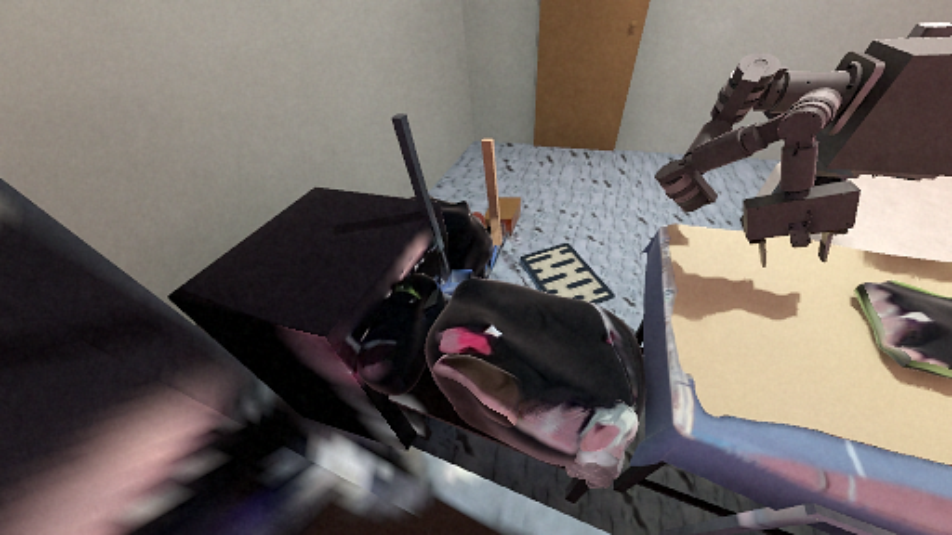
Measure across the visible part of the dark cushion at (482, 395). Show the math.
True size ≈ 19.2 cm
Opposite edges: (433, 371), (518, 413)
Apparent size = √((518 − 433)² + (413 − 371)²) = 95 px
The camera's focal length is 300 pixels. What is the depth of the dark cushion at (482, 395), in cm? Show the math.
Distance from the camera = focal length × true size ÷ apparent size = 300 × 19.2 ÷ 95 = 60.6 cm
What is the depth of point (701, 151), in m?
0.688
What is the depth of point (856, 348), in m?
0.592
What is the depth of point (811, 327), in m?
0.631
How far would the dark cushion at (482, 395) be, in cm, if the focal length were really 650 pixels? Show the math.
Distance from the camera = focal length × true size ÷ apparent size = 650 × 19.2 ÷ 95 = 131.4 cm
